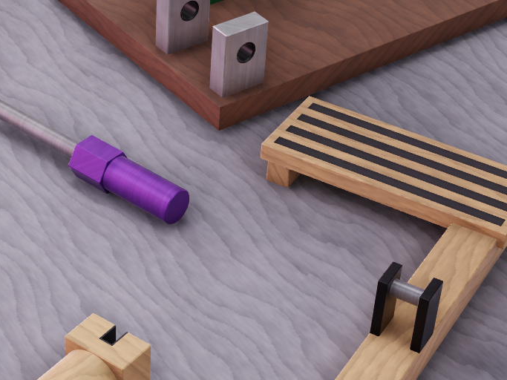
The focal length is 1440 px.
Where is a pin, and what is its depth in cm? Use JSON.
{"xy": [99, 154], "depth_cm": 45.7}
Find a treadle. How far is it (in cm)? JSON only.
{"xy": [344, 140], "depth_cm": 46.6}
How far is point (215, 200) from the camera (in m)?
0.462
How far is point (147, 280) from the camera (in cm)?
43.0
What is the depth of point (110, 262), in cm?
43.6
